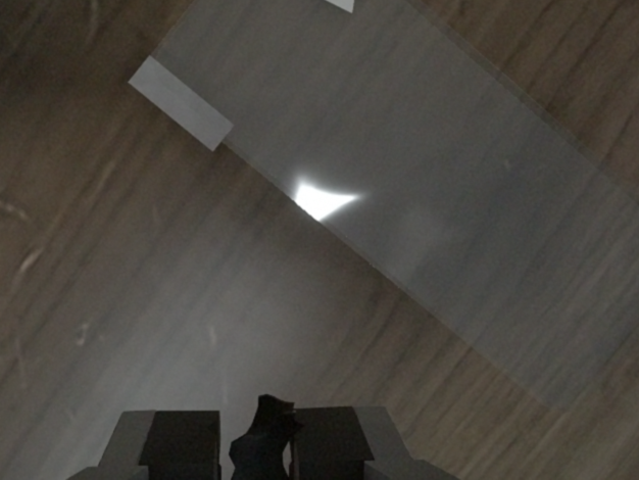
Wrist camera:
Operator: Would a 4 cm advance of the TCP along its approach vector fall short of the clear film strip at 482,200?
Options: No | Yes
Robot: Yes
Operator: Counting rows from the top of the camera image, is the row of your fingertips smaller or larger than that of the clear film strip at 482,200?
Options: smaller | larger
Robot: larger
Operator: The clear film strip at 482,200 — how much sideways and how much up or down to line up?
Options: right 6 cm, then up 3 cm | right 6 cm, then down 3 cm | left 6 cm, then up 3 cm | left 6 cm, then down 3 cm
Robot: right 6 cm, then up 3 cm
